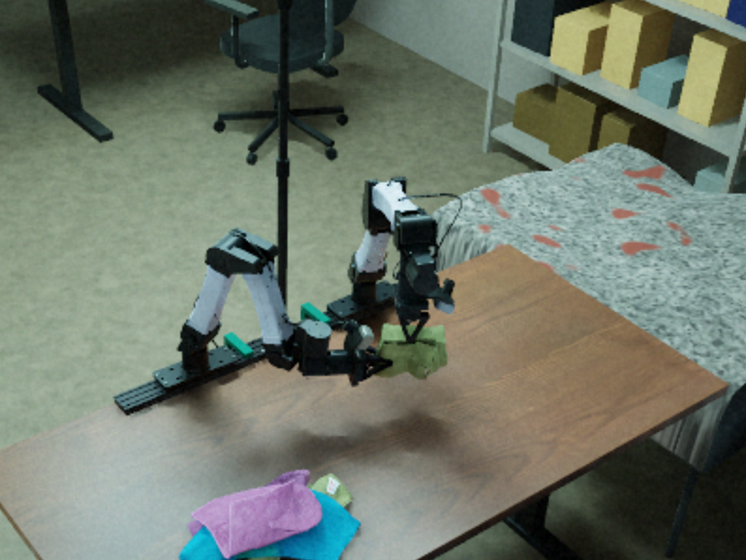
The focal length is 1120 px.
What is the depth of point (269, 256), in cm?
239.3
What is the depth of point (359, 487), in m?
2.428
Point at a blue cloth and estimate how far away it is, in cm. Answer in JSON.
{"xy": [339, 519], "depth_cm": 231.7}
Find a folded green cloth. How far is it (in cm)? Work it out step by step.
Position in the image: (421, 350)
Edge pixels: (378, 350), (447, 352)
Apparent size = sqrt((447 - 378)**2 + (352 - 350)**2) = 69 px
True size ~ 15.9 cm
Depth = focal length * true size / apparent size = 1120 * 15.9 / 69 = 258.1 cm
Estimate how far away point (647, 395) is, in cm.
271.1
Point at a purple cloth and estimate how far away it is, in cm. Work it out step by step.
Position in the image: (228, 519)
Edge pixels: (210, 531), (317, 498)
Apparent size = sqrt((317 - 210)**2 + (531 - 498)**2) = 112 px
True size ~ 22.7 cm
Depth = focal length * true size / apparent size = 1120 * 22.7 / 112 = 227.0 cm
